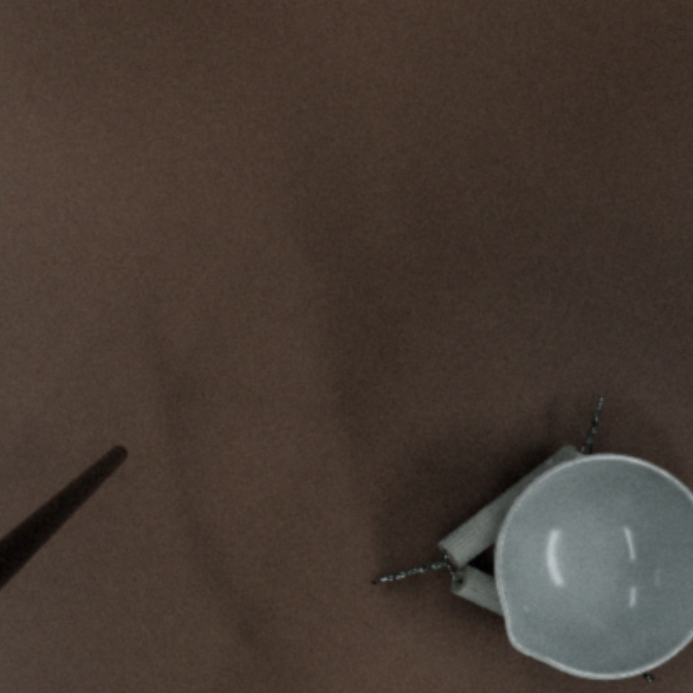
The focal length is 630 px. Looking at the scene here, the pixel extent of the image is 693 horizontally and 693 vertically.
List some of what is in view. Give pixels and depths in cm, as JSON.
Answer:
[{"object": "white clay triangle", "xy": [468, 586], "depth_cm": 21.2}, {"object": "white bowl", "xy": [621, 606], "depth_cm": 22.1}]

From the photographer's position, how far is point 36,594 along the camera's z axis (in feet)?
0.597

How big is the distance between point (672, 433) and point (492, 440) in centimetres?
6.3

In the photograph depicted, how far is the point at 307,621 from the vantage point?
0.207 metres

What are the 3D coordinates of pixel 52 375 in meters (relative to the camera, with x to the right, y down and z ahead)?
(-0.101, 0.010, 0.196)

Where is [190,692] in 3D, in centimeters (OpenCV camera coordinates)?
(-5.3, 11.8, 19.2)

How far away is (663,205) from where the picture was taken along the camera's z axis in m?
0.267

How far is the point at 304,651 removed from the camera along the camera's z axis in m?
0.205

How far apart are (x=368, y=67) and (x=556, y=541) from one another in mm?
172

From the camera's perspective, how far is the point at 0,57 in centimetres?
21.0

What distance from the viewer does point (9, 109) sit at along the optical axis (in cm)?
20.7

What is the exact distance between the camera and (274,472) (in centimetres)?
21.3

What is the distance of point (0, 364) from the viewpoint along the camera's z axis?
0.192 metres
